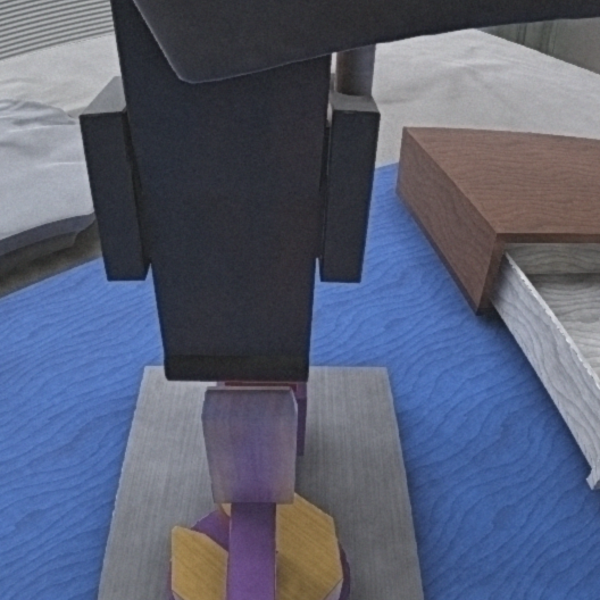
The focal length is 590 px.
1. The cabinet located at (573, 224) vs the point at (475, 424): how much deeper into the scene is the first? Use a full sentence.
Measured from the camera, the cabinet located at (573, 224) sits behind the point at (475, 424) by 4.2 cm.
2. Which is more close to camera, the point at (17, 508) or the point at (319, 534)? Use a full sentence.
Of the point at (17, 508) and the point at (319, 534), the lower depth value goes to the point at (319, 534).
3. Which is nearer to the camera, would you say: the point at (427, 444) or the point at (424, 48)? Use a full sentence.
Of the point at (427, 444) and the point at (424, 48), the one in front from the camera's view is the point at (427, 444).
